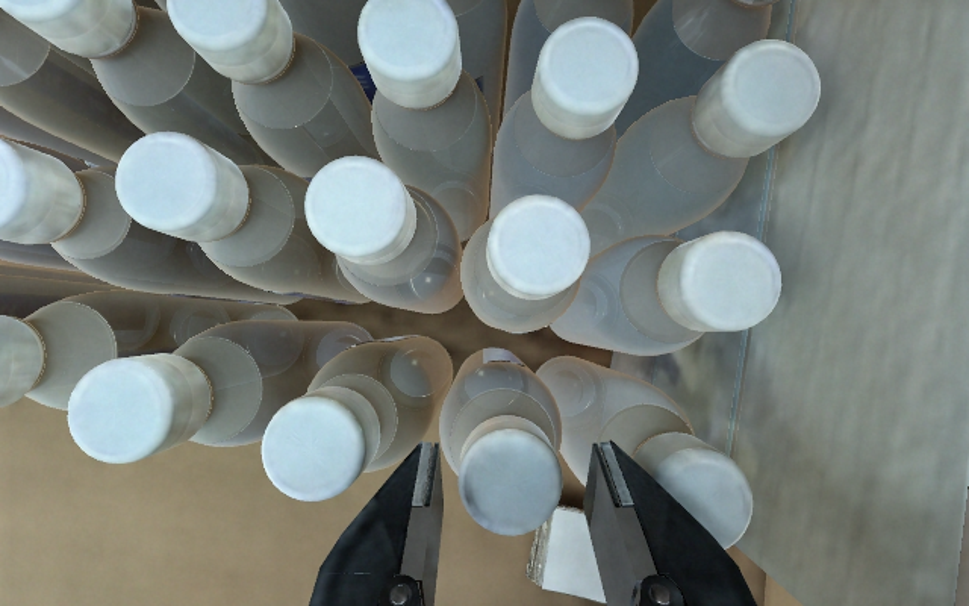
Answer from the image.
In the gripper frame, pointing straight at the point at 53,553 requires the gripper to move down.
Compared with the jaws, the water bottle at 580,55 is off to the right.
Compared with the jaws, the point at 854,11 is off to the right.
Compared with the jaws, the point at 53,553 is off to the left.
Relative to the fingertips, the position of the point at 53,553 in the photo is lower.
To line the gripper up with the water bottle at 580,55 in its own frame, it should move 2.1 cm right and 11.5 cm up.
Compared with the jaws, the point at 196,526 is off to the left.
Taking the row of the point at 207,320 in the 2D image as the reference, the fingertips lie below it.
